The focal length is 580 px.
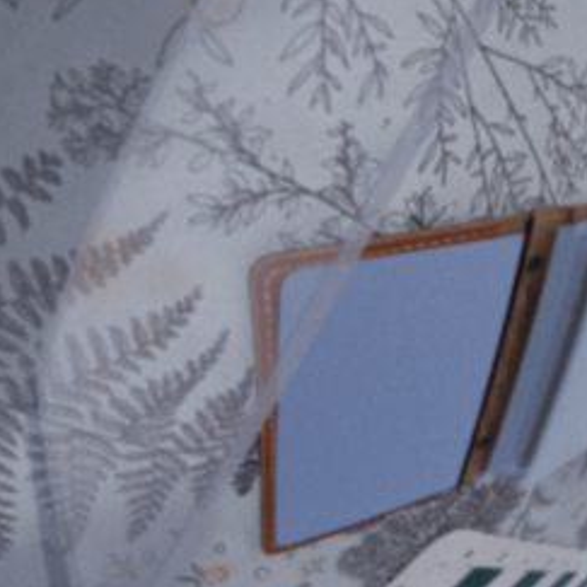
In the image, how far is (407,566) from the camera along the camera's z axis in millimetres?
212

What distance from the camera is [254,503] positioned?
0.507 ft

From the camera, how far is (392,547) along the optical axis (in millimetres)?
202

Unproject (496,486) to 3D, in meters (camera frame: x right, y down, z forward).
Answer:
(0.080, 0.080, 0.215)

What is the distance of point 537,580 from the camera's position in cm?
31.3

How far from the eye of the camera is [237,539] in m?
0.16

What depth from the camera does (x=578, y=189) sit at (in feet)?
0.49

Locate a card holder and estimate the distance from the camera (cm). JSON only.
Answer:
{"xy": [455, 387], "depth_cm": 15.8}

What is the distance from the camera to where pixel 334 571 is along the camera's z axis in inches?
7.61

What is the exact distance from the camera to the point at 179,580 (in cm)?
16.0
